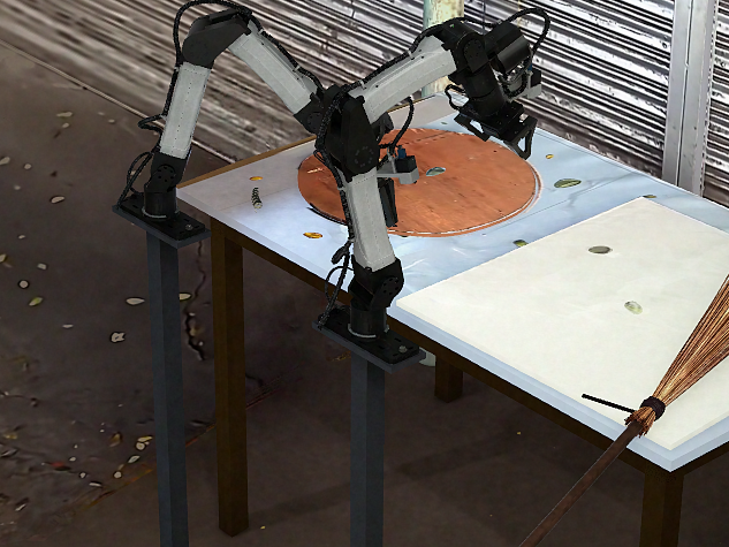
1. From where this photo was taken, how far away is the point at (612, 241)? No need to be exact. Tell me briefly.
The point at (612, 241) sits about 4.1 m away.
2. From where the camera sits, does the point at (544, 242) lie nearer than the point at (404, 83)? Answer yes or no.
No.
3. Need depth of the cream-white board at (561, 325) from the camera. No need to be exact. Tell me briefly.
Looks like 3.9 m.
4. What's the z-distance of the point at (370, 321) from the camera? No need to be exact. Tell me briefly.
Roughly 3.8 m.
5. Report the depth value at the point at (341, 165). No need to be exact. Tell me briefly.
Close to 3.6 m.
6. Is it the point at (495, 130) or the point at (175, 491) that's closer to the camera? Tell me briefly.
The point at (495, 130) is nearer.
